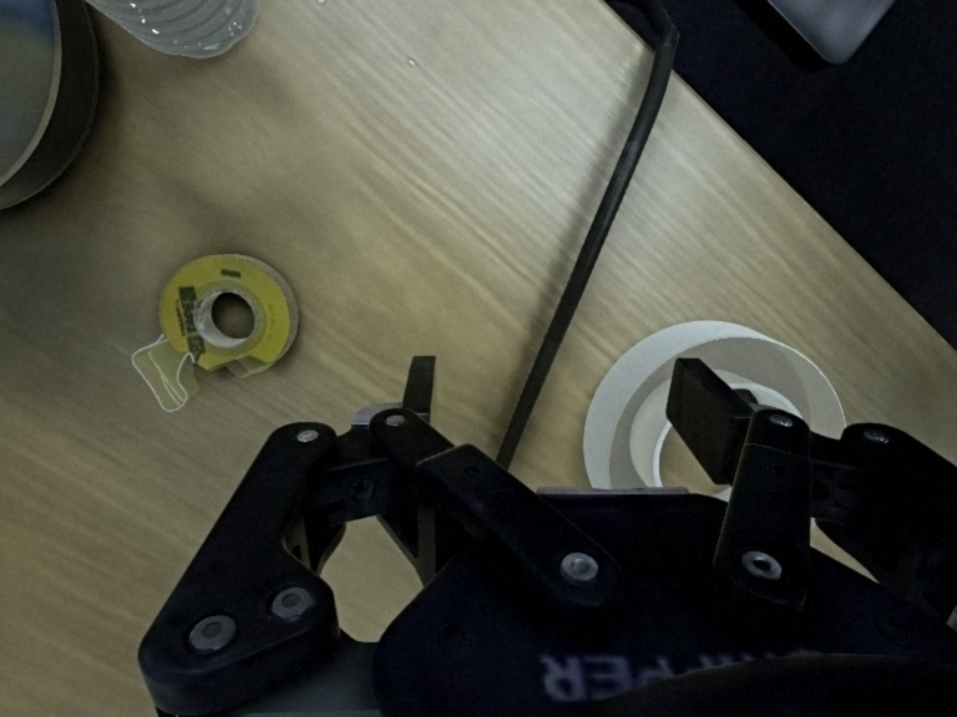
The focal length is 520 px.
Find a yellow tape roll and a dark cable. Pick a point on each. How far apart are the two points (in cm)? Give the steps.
Yellow tape roll: pixel (166, 380), depth ≈ 23.4 cm
Dark cable: pixel (652, 14), depth ≈ 24.1 cm
Difference in the image plane ≈ 28.0 cm
Depth difference = 24.1 - 23.4 = 0.7 cm
Distance = sqrt(difference in the image plane^2 + depth difference^2) = sqrt(28.0^2 + 0.7^2) = 28.0 cm
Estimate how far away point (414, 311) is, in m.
0.255
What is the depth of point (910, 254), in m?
1.105
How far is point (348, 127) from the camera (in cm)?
23.4
